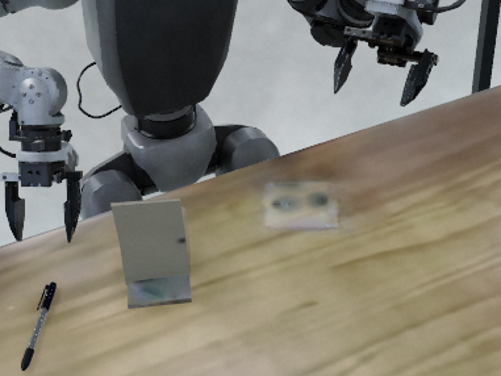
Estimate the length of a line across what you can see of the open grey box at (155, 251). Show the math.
Physical size ≈ 8.6 cm
Edge pixels: (121, 255), (190, 249)
Size in the image = √((190 − 121)² + (255 − 249)²) = 69 px
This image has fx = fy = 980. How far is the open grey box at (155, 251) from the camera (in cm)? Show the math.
Distance from the camera = focal length × physical size ÷ size in the image = 980 × 8.6 ÷ 69 = 122.1 cm
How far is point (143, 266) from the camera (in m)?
1.216
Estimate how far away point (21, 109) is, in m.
1.167
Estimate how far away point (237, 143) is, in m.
1.520
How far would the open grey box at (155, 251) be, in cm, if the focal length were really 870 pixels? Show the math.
Distance from the camera = focal length × physical size ÷ size in the image = 870 × 8.6 ÷ 69 = 108.4 cm
